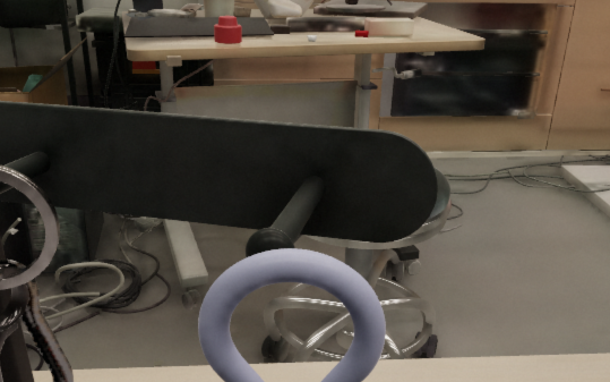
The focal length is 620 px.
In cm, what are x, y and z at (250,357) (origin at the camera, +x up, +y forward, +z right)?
(-36.7, 134.8, -12.0)

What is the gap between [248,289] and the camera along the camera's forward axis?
0.07m

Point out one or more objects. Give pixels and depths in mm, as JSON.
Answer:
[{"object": "silver metal key ring", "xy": [3, 173], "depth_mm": 124}]

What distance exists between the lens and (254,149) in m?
0.14

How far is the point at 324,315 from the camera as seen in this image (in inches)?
59.21

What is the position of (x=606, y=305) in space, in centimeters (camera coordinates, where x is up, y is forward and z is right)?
(-29.3, 158.7, 77.0)

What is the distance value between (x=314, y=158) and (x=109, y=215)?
6.401ft

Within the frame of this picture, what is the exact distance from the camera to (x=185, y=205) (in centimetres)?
14.3

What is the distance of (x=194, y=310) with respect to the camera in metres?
1.51

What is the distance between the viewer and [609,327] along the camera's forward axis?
1.50 metres

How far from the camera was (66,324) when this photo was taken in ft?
4.71

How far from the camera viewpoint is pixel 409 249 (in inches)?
65.18

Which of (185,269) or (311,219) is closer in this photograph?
(311,219)

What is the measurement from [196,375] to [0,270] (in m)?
0.27

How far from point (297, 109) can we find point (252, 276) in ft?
5.75

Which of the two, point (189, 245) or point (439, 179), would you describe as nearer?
point (439, 179)

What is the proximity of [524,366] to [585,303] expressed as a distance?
133.9 cm

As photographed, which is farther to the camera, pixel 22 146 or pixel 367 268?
pixel 367 268
